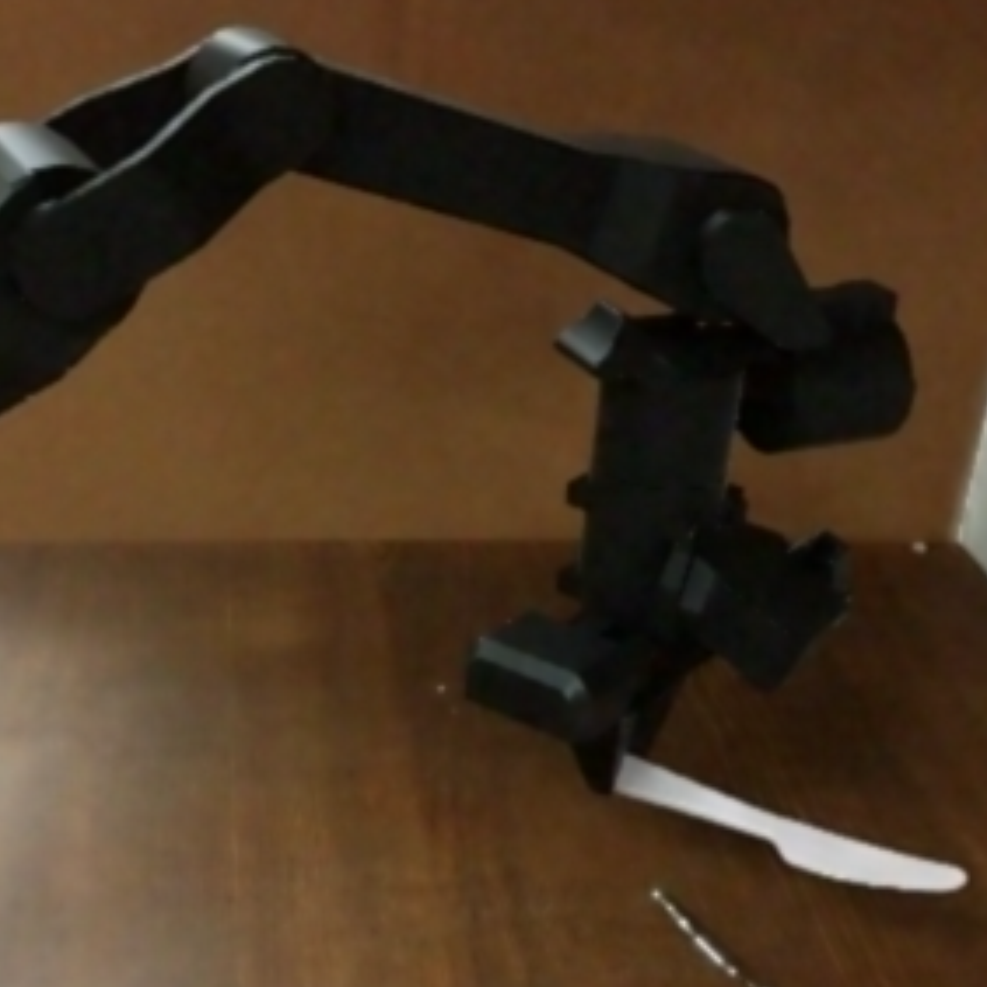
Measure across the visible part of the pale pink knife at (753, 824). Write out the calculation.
True size ≈ 14.8 cm
Edge pixels: (617, 777), (938, 888)
Size in the image = √((938 - 617)² + (888 - 777)²) = 340 px
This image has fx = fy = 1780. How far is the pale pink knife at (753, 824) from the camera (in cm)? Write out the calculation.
Depth = focal length · true size / size in the image = 1780 · 14.8 / 340 = 77.5 cm
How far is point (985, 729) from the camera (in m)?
1.020
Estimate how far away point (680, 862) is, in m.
0.887
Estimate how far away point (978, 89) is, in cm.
108.3
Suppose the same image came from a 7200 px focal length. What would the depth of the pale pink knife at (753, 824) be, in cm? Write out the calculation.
Depth = focal length · true size / size in the image = 7200 · 14.8 / 340 = 313.4 cm
